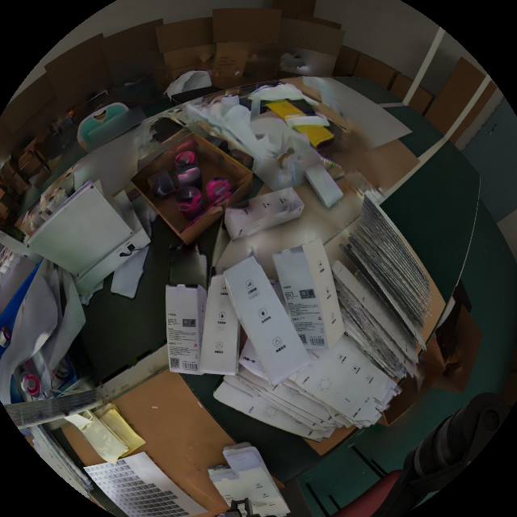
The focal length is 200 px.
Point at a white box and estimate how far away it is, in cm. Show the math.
Position in the image: (252, 308)
Edge pixels: (244, 330), (285, 310)
Apparent size = sqrt((285 - 244)^2 + (330 - 310)^2) = 46 px
True size ≈ 6.0 cm
Depth = focal length * true size / apparent size = 200 * 6.0 / 46 = 26.1 cm
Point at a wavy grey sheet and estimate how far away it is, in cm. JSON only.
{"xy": [43, 306], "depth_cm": 26.7}
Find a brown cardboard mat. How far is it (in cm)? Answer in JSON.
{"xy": [158, 417], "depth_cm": 30.9}
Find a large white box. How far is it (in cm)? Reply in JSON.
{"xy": [86, 242], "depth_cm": 32.2}
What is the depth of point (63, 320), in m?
0.287
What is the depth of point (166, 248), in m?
0.458
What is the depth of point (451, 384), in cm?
59.7
